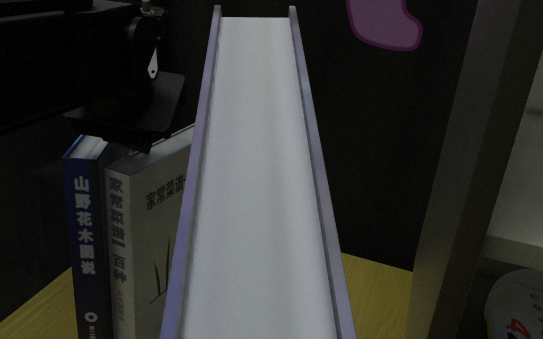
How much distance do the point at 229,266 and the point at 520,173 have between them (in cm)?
37.2

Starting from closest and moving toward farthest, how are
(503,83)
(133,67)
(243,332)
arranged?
(243,332) → (503,83) → (133,67)

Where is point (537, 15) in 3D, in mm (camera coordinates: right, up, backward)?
(127, 73, -258)

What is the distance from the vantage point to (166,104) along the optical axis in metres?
0.499

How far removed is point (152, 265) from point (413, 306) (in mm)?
292

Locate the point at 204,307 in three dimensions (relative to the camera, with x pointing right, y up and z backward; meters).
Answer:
(-0.012, -0.024, -0.093)

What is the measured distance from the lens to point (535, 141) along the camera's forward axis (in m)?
0.484

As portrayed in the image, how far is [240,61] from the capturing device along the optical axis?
0.173 metres

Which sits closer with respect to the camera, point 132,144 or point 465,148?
point 465,148

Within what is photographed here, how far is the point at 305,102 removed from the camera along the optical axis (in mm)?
145

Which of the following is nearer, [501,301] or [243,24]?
[243,24]

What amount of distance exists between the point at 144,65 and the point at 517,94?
0.945ft

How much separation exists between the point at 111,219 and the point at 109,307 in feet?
0.372

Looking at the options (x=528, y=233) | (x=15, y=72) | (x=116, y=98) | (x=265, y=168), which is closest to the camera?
(x=265, y=168)

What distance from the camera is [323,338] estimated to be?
3.48 inches

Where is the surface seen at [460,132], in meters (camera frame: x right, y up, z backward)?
(0.149, 0.029, -0.426)

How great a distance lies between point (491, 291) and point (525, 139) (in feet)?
0.606

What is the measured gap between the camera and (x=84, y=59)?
36.7cm

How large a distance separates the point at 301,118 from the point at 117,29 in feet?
0.979

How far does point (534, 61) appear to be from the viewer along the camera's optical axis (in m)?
0.266

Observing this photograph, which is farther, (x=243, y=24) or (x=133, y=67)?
(x=133, y=67)

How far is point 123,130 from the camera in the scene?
504mm

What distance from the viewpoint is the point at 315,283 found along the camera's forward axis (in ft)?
0.321
